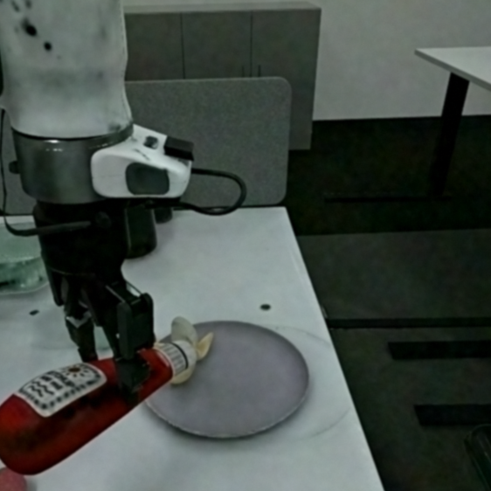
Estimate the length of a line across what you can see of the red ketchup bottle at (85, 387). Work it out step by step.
Real size: about 7.3 cm
Opposite edges: (69, 365), (112, 425)
Apparent size = sqrt((112 - 69)^2 + (425 - 365)^2) = 74 px
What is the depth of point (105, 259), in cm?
42.6
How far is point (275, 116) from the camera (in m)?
1.27
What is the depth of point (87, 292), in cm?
44.8
